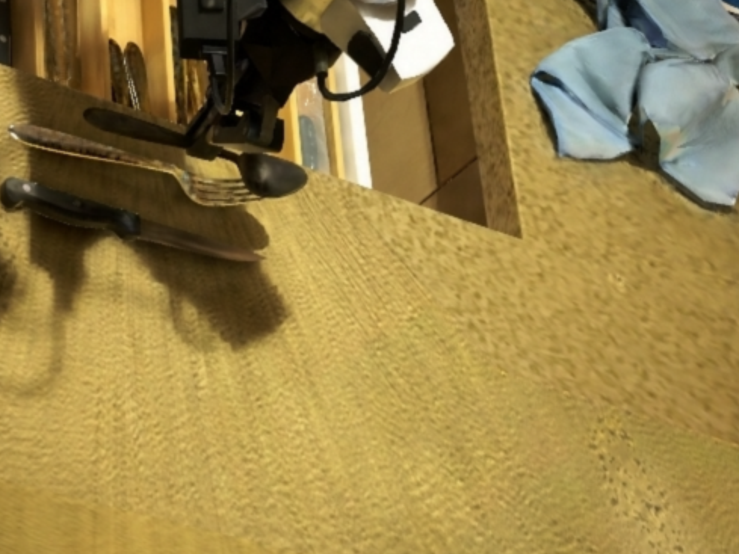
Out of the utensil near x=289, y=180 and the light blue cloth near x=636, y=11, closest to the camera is the utensil.
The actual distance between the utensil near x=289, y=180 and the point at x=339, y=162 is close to 0.30 m.
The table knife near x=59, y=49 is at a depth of 2.19 m.
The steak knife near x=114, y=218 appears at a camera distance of 1.94 m.
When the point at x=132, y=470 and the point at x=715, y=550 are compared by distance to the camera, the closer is the point at x=132, y=470.
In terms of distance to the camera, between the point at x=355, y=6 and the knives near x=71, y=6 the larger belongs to the knives near x=71, y=6.
